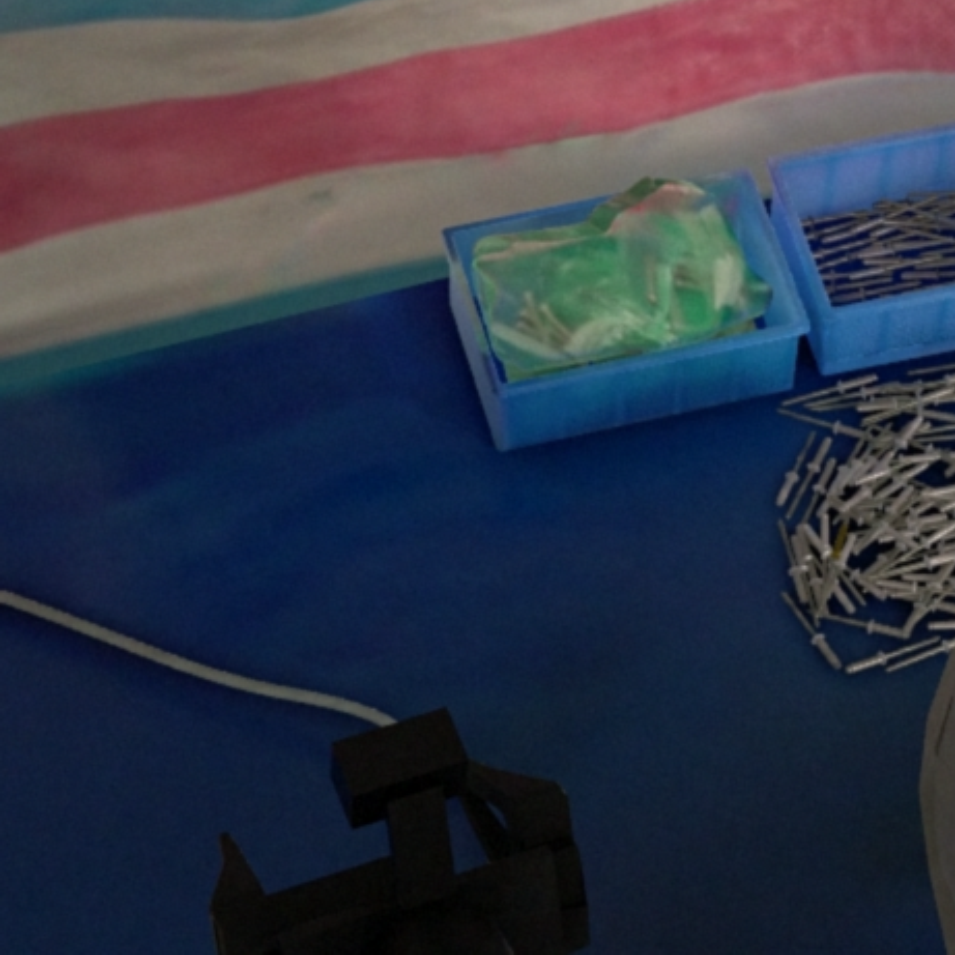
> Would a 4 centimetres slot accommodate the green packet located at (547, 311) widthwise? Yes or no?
no
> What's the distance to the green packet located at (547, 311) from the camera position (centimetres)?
Looks like 164 centimetres.
